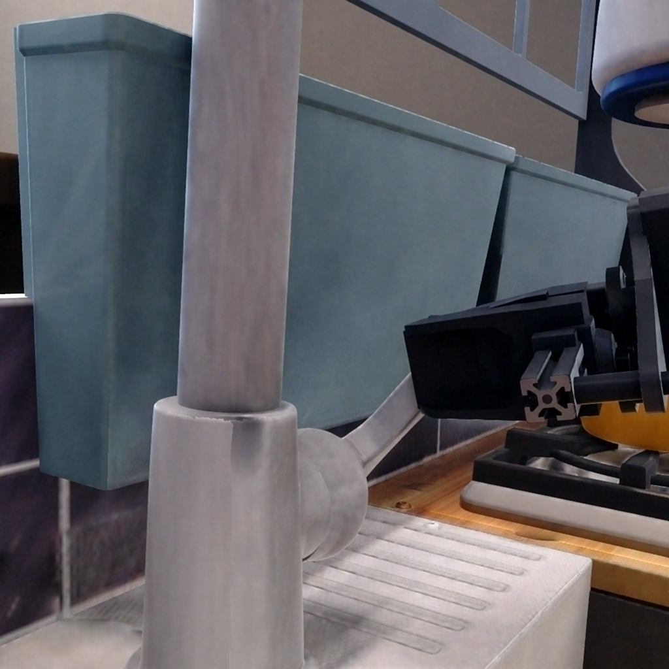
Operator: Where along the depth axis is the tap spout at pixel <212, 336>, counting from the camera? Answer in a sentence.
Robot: It's roughly 0.196 meters from the lens.
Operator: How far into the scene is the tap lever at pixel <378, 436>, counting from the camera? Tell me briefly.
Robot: Roughly 0.244 meters.
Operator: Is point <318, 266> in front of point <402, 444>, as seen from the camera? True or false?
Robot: True
